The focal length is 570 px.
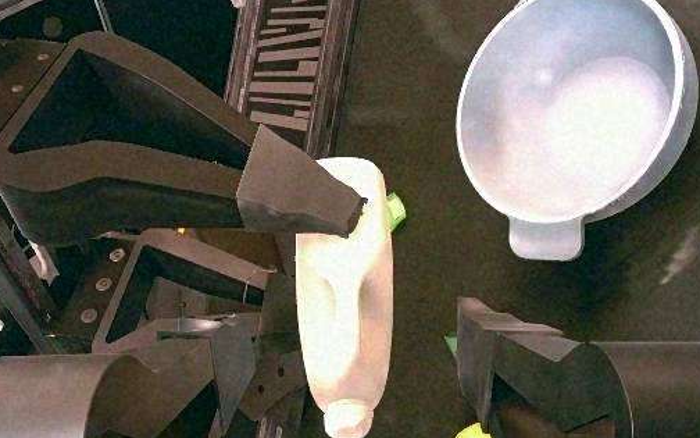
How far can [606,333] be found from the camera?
12.05 inches

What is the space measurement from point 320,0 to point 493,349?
19.22 inches

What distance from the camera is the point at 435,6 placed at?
42.7cm

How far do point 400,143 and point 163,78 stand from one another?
314 millimetres

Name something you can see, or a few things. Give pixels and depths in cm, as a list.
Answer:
- bowl (617,104): 31.0 cm
- white jug (327,274): 13.7 cm

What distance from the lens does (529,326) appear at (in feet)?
0.408

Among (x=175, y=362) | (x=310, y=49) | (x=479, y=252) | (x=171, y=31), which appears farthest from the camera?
(x=171, y=31)

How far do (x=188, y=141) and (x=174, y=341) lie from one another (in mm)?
55

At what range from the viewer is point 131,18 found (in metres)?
0.586

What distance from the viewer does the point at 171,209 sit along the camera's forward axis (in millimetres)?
128

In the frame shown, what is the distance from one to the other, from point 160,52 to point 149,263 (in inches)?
18.72

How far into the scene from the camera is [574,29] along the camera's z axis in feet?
1.037

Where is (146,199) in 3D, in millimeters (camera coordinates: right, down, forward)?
(-44, -4, 125)

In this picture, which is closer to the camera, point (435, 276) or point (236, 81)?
point (435, 276)

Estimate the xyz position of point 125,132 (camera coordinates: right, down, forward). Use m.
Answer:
(-0.241, -0.092, 0.617)

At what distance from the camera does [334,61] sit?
0.491 meters

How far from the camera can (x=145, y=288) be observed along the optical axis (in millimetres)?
202

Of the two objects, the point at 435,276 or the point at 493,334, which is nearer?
the point at 493,334
